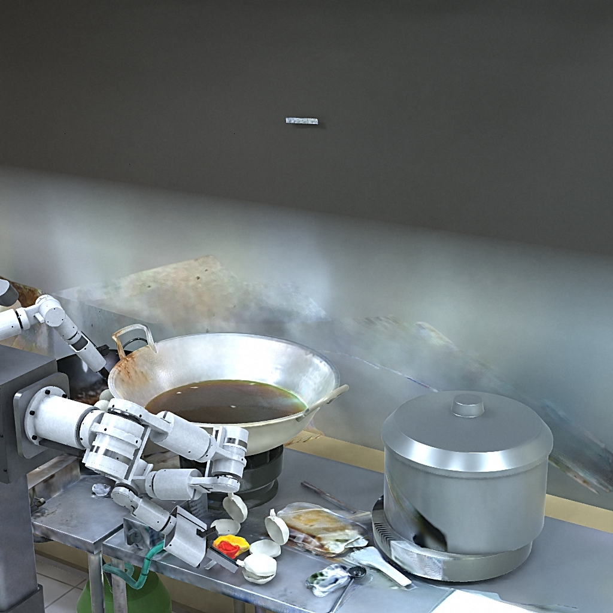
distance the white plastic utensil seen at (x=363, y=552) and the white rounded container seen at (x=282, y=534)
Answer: 21 cm
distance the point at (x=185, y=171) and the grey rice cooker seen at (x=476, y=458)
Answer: 141 cm
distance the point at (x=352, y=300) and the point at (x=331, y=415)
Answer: 39 cm
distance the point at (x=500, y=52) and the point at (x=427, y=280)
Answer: 66 cm
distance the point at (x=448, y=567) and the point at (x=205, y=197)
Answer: 142 cm
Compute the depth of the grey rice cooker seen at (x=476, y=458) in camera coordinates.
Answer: 274 cm
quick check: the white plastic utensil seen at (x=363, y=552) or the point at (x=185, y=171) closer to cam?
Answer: The white plastic utensil seen at (x=363, y=552)
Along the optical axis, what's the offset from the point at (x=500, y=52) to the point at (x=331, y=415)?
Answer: 62 cm
